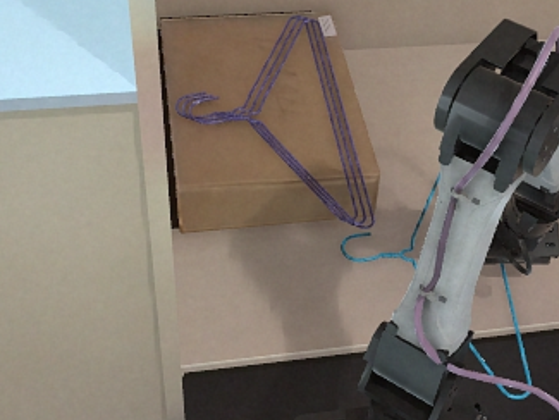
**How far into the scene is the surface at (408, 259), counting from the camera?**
Around 1.23 m.

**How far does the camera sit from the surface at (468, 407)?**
Around 1.01 m.

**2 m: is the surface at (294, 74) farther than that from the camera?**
No.

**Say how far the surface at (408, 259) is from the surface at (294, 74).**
Around 0.31 m.

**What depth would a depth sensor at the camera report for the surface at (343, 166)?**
Around 1.23 m.

